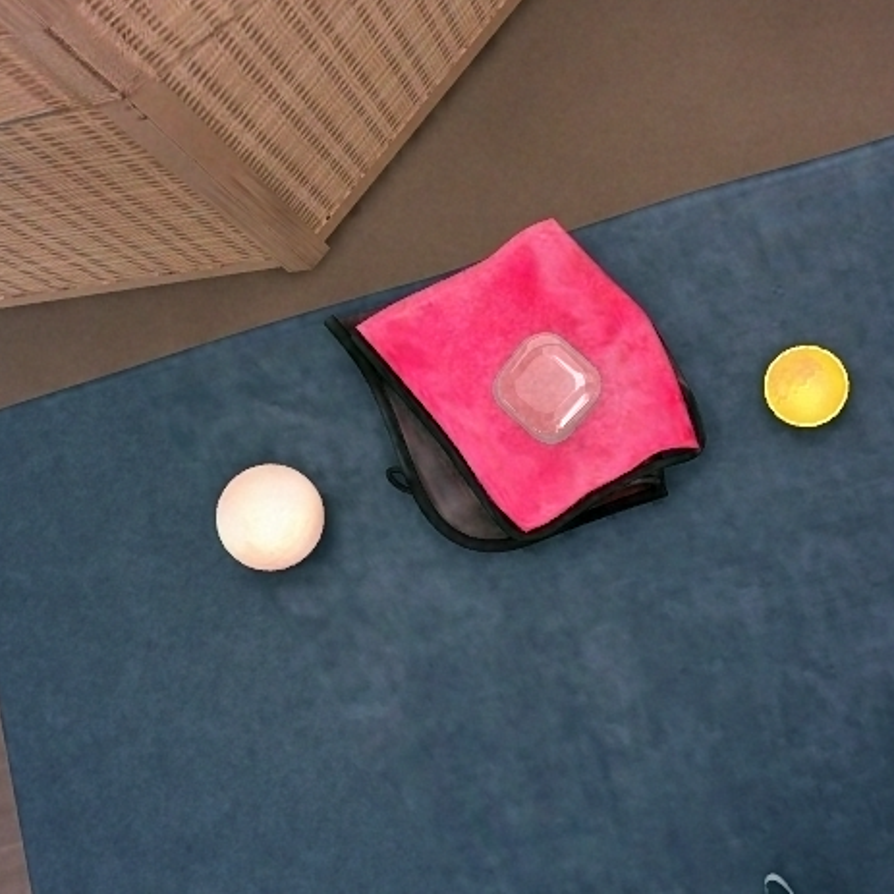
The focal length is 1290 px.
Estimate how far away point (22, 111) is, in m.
1.148
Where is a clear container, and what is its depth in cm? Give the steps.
Pixel: (551, 392)
Endpoints: (511, 357), (584, 418)
Size in the image = √((584 − 511)² + (418 − 357)²) = 95 px
Real size ≈ 5.4 cm
Depth = focal length × real size / size in the image = 1290 × 5.4 / 95 = 73.3 cm
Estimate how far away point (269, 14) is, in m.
1.227
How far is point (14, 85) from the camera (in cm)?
110.1
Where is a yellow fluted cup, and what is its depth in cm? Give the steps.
Pixel: (813, 387)
Endpoints: (765, 386), (847, 386)
Size in the image = 847 − 765 = 82 px
Real size ≈ 4.6 cm
Depth = focal length × real size / size in the image = 1290 × 4.6 / 82 = 72.4 cm
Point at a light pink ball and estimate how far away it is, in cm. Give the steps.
Pixel: (257, 499)
Endpoints: (216, 516), (324, 516)
Size in the image = 324 − 216 = 108 px
Real size ≈ 6.2 cm
Depth = focal length × real size / size in the image = 1290 × 6.2 / 108 = 74.1 cm
